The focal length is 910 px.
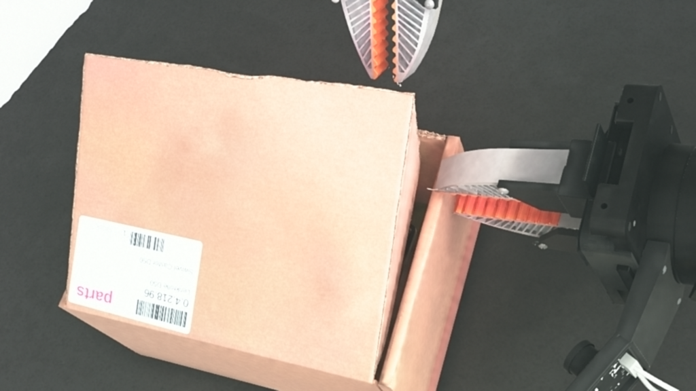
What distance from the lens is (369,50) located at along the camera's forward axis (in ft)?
1.420

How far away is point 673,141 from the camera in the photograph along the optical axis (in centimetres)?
37.5

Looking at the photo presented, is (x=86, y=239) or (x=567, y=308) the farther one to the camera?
(x=567, y=308)

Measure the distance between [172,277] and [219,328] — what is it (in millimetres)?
33

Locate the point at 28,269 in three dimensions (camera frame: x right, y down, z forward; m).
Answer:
(-0.200, 0.046, 0.569)

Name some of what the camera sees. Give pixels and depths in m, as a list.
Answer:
- open cardboard box (293, 202): 0.395 m

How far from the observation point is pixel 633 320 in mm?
341

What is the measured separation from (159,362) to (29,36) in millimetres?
300

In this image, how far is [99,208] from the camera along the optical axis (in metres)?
0.431

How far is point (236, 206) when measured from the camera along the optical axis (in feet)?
1.329

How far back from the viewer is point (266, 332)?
0.402 metres

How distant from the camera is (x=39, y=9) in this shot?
2.264ft

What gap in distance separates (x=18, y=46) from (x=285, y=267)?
38.3 cm

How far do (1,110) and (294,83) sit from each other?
0.329 metres

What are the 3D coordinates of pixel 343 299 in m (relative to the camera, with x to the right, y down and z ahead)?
(-0.002, 0.044, 0.388)

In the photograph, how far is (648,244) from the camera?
351 mm

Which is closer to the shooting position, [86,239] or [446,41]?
[86,239]
